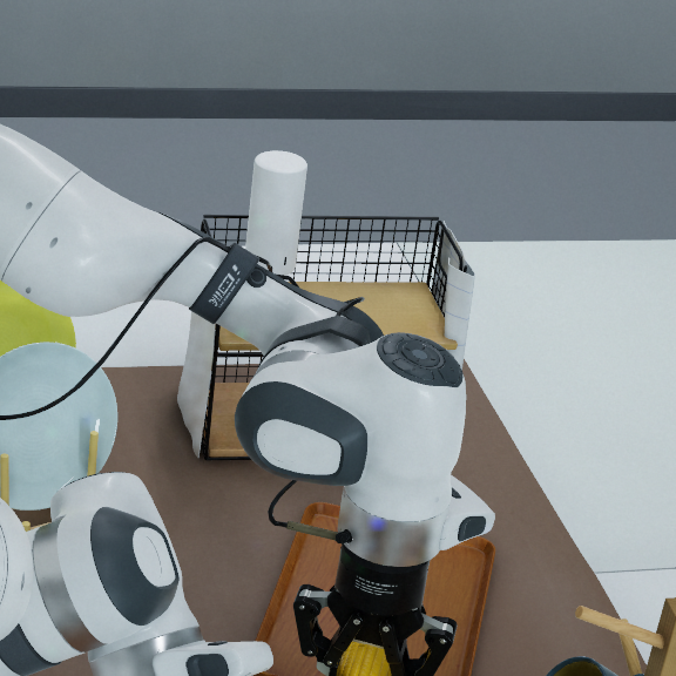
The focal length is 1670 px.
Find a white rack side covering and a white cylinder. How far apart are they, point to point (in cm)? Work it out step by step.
White rack side covering: at (190, 379), depth ≈ 203.5 cm
White cylinder: at (265, 202), depth ≈ 185.8 cm
Gap in the image plane ≈ 21.9 cm
Depth gap = 203.5 - 185.8 = 17.7 cm
Distance = √(gap in the image plane² + depth gap²) = √(21.9² + 17.7²) = 28.2 cm
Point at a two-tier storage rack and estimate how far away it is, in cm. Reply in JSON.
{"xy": [398, 312], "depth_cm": 200.0}
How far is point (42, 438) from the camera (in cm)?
181.3
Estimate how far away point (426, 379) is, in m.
1.280
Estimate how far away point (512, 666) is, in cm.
170.5
